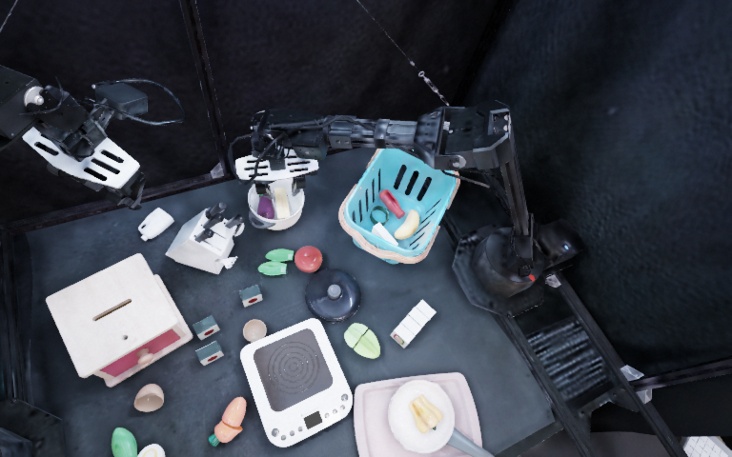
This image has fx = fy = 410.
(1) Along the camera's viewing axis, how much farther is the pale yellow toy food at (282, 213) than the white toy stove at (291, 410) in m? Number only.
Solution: 0.178
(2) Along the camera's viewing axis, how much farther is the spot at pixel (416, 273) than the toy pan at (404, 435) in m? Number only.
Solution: 0.166
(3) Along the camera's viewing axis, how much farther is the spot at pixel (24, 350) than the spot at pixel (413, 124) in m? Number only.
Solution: 0.092
